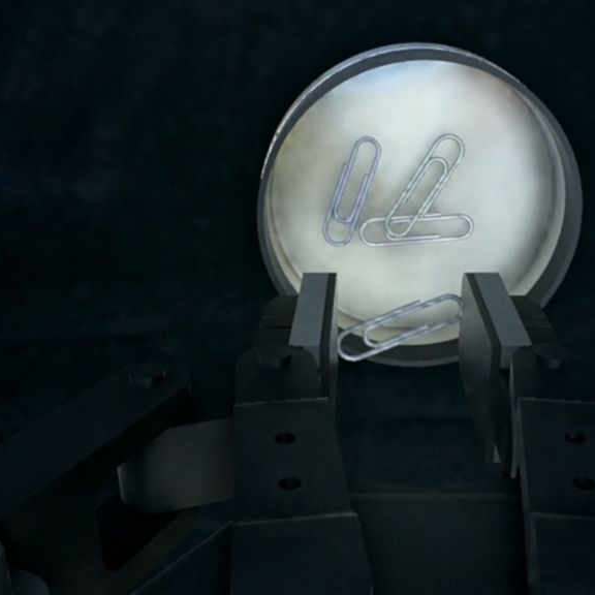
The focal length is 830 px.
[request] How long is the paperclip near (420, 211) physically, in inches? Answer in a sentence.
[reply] The longest measurement of the paperclip near (420, 211) is around 1.1 in.
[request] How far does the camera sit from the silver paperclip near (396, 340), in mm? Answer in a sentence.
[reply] In camera coordinates, the silver paperclip near (396, 340) has a depth of 172 mm.
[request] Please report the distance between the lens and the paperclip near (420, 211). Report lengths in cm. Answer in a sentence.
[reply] The z-distance from the camera to the paperclip near (420, 211) is 20.0 cm.
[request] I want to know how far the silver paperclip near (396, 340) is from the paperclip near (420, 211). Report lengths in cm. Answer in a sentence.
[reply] A string stretched from the silver paperclip near (396, 340) to the paperclip near (420, 211) would measure 4.1 cm.
